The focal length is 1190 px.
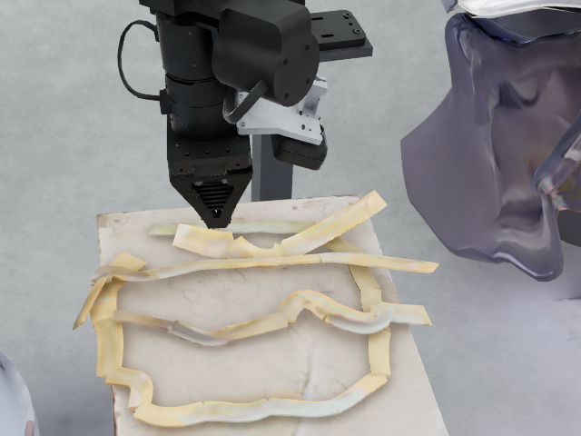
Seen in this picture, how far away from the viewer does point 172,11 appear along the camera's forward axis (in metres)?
0.860

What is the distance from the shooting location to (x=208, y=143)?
943 millimetres

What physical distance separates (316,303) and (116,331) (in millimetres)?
172

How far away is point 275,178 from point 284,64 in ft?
2.079

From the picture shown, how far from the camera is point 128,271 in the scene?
105.4 cm

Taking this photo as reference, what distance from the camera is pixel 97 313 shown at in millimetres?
1020

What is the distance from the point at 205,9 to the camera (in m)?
0.858

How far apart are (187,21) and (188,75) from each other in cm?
4.5

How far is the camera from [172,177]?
3.130 feet

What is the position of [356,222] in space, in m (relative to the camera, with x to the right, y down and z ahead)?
(0.061, 0.004, 1.107)

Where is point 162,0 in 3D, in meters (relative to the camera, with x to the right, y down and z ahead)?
(-0.092, -0.157, 0.860)

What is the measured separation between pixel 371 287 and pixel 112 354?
0.238 meters

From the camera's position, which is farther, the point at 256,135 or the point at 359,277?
the point at 256,135

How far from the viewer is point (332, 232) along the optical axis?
3.617 ft

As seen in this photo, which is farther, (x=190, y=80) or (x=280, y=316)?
(x=280, y=316)

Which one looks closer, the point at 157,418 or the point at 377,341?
the point at 157,418

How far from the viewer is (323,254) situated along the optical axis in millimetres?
1086

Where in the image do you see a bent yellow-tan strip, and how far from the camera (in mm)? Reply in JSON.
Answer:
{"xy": [421, 266], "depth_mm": 1044}
